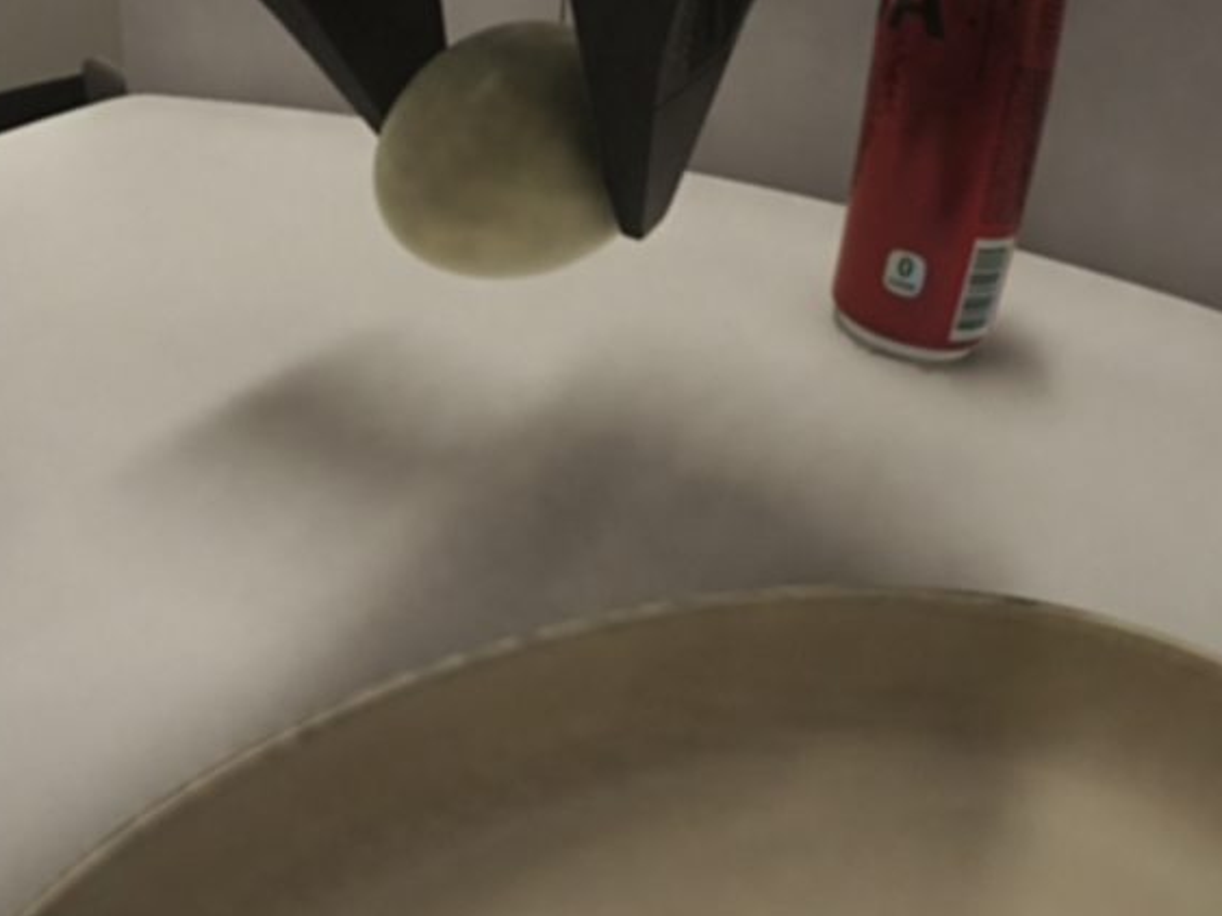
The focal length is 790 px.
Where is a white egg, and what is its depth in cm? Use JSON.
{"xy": [493, 176], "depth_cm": 11.8}
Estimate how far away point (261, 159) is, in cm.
39.0
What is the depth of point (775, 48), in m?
0.352
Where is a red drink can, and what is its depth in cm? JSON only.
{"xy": [960, 224], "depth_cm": 20.5}
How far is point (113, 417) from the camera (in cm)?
18.5
